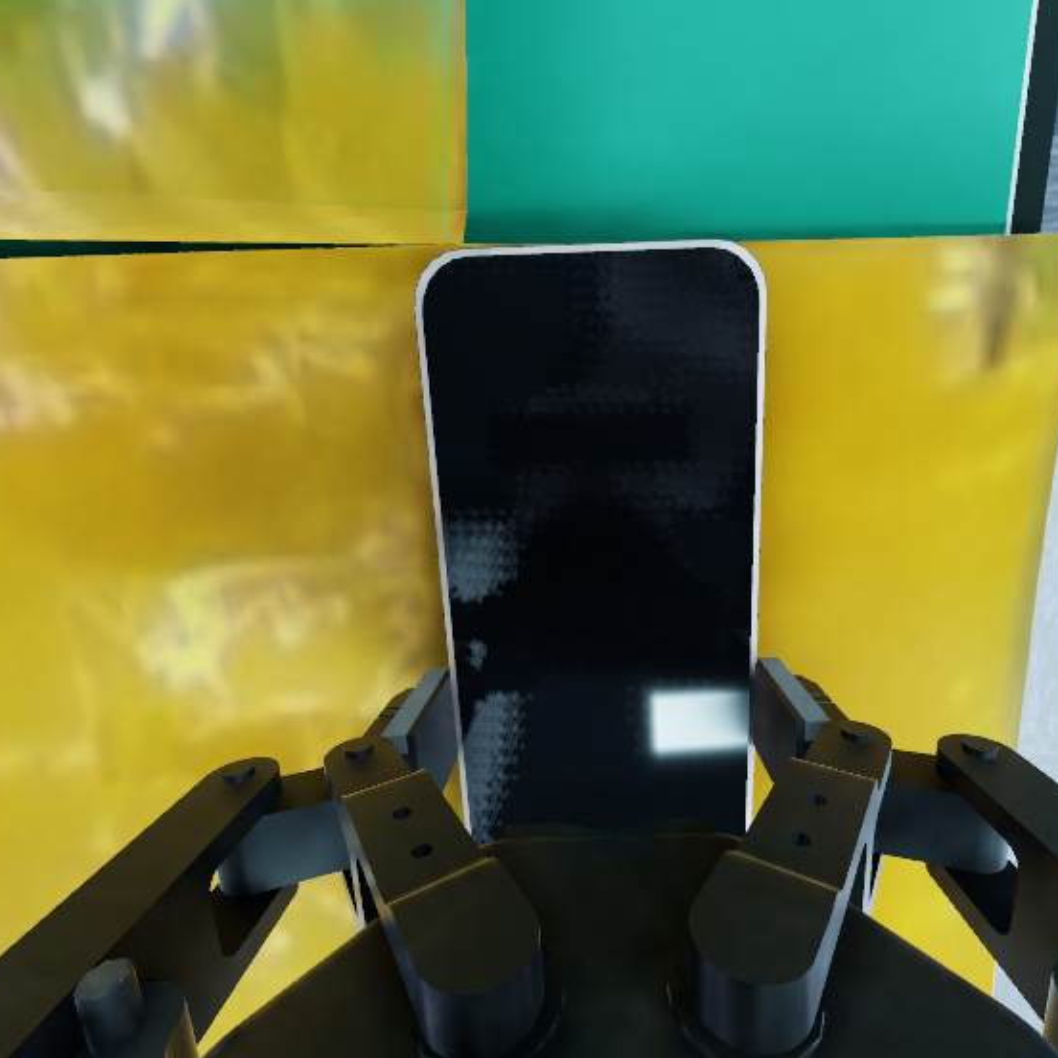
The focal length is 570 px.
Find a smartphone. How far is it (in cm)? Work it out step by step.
Position in the image: (549, 464)
Edge pixels: (437, 546), (760, 536)
Apparent span = √((760 − 437)² + (546 − 536)²) = 323 px
Actual span ≈ 7.4 cm
Distance = focal length × actual span / apparent span = 570 × 7.4 / 323 = 13.1 cm
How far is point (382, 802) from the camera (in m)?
0.080
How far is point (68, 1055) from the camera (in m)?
0.059
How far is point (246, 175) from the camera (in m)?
0.145
